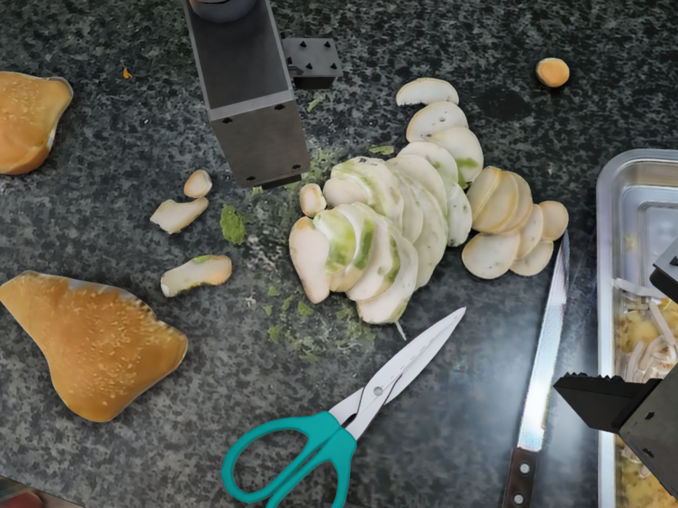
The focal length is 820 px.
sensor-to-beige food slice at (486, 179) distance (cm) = 67
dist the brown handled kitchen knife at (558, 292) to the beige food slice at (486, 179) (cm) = 11
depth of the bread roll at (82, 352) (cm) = 59
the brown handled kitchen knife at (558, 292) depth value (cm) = 63
